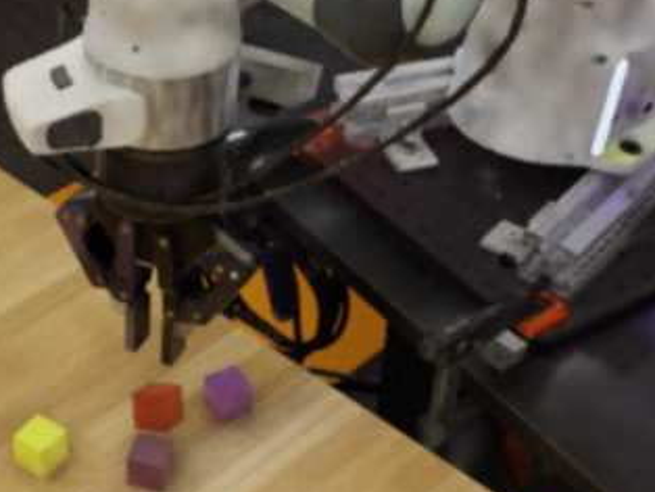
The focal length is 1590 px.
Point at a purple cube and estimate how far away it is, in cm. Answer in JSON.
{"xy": [228, 384], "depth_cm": 109.6}
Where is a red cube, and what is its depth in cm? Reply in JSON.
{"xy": [153, 401], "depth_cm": 105.4}
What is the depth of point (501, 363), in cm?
106.7
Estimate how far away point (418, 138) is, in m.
1.245
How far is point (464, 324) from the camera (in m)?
1.049
